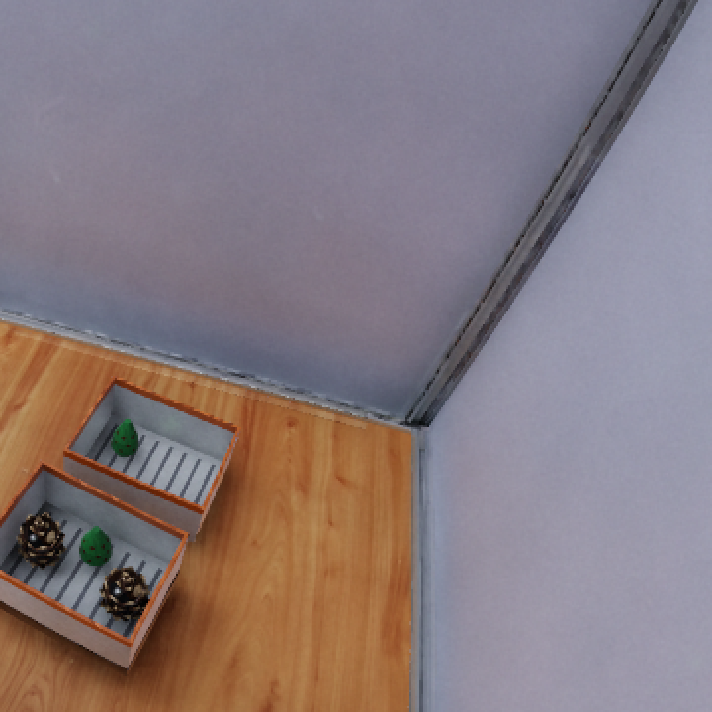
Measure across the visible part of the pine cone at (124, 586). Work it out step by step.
Real size ≈ 4.3 cm
Edges: (124, 567), (124, 621)
Size in the image = 621 - 567 = 54 px
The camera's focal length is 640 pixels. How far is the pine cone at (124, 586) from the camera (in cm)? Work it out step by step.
Distance from the camera = focal length * real size / size in the image = 640 * 4.3 / 54 = 51.0 cm
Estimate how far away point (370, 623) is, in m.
0.604
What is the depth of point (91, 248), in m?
0.688
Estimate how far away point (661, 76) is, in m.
0.433
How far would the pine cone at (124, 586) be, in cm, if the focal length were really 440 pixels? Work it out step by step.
Distance from the camera = focal length * real size / size in the image = 440 * 4.3 / 54 = 35.0 cm
